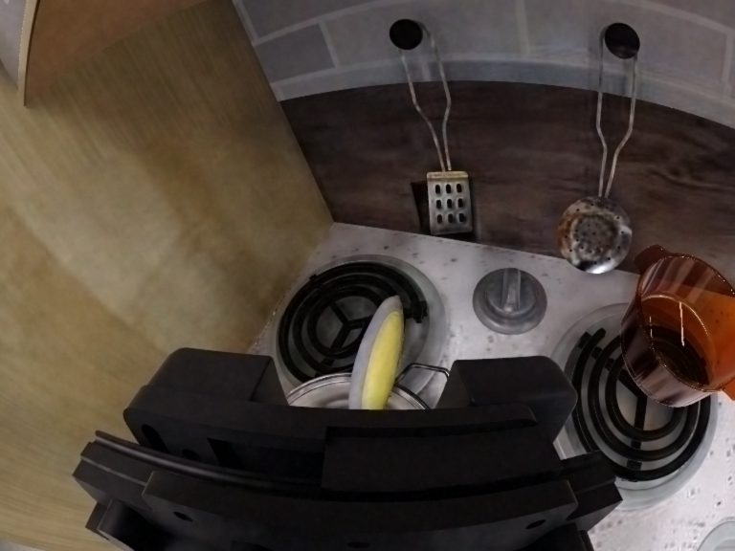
Estimate depth: the stove knob @ (516, 297). A rough figure will do.

19 cm

how far apart the surface at (417, 313) and the hanging strainer ladle @ (596, 207)
A rough figure will do.

14 cm

Find the real distance, not the image one, between the surface at (116, 473) and the stove knob @ (516, 297). A rough figure will do.

20 cm

Distance of the clear brown orange pot @ (695, 310) from the lens? A rough figure will do.

13 cm

how far away is the hanging strainer ladle @ (596, 207) from the camera in this shot
A rough figure will do.

16 cm

